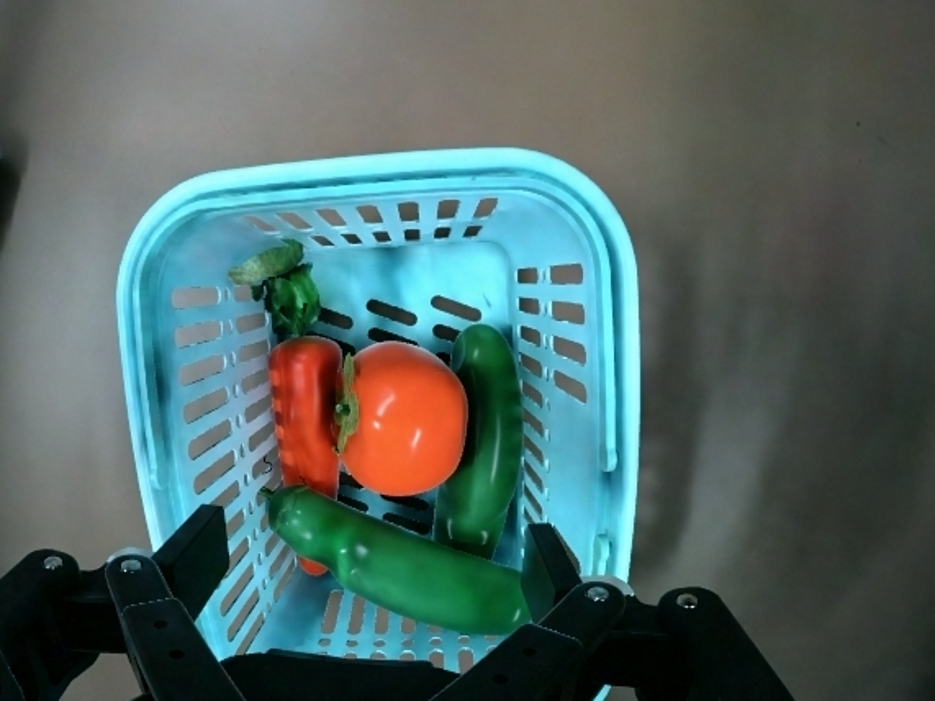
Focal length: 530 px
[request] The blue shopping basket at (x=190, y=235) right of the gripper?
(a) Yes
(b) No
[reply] (b) No
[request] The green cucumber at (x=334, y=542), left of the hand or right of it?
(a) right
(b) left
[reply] (b) left
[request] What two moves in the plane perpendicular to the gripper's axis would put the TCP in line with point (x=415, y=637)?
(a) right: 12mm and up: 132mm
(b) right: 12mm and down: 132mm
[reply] (b) right: 12mm and down: 132mm
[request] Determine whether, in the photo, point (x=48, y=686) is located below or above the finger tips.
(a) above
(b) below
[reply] (b) below
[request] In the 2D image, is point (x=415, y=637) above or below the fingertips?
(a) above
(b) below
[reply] (b) below
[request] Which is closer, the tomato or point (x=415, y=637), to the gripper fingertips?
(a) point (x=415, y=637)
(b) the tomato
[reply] (b) the tomato
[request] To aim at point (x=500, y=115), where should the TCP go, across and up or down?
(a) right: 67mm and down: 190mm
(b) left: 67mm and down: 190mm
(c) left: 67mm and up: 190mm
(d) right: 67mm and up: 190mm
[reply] (d) right: 67mm and up: 190mm
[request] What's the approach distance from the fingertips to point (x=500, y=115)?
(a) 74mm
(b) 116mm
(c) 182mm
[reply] (c) 182mm
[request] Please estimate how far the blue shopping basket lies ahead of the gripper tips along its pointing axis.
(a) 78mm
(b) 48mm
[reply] (b) 48mm
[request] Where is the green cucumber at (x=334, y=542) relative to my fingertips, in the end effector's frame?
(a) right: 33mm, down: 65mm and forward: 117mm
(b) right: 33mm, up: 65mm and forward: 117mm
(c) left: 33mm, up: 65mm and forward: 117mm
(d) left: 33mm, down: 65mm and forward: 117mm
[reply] (d) left: 33mm, down: 65mm and forward: 117mm
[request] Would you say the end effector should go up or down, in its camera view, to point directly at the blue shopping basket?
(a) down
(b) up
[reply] (b) up
